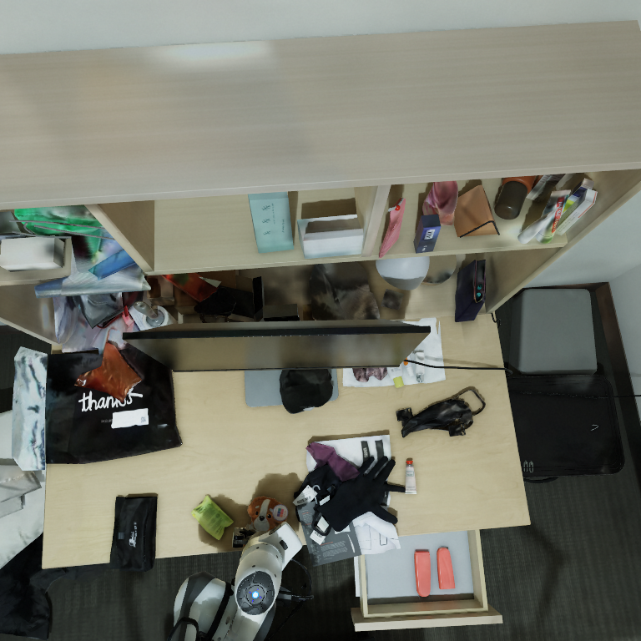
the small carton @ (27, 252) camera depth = 0.90 m.
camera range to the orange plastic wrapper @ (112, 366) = 1.35 m.
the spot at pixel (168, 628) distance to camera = 1.92 m.
